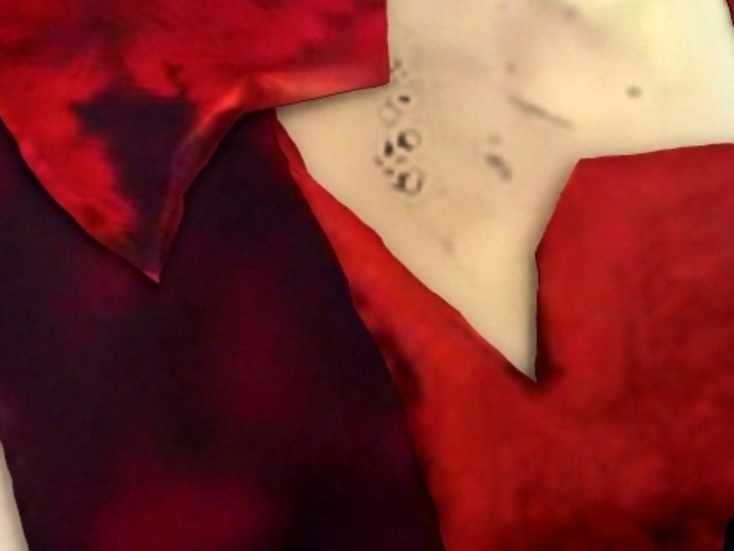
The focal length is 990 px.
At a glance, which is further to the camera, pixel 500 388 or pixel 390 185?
pixel 390 185

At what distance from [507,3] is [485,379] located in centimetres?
20.3

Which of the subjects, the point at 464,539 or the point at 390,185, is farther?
the point at 390,185

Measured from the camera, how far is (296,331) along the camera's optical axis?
40.8 centimetres

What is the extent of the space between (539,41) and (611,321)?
5.95 inches

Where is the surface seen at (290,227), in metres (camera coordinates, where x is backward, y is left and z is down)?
(-0.429, 0.034, -0.021)

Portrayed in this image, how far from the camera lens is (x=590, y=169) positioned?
1.505 feet

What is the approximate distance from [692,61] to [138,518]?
1.110 feet

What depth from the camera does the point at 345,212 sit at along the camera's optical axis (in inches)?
17.19

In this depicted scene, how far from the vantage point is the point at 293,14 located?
1.577 ft

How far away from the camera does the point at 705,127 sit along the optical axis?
19.05 inches

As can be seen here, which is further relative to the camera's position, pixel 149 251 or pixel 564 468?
pixel 149 251

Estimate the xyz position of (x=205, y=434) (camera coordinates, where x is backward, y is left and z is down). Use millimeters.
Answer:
(-384, 63, 62)

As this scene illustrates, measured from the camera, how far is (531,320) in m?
0.43

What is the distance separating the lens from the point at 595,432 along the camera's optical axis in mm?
394

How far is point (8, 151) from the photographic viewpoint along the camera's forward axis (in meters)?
0.43

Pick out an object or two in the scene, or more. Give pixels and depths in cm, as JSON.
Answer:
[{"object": "dark maroon cut fabric", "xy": [202, 484], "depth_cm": 37.5}]

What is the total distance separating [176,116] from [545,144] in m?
0.17
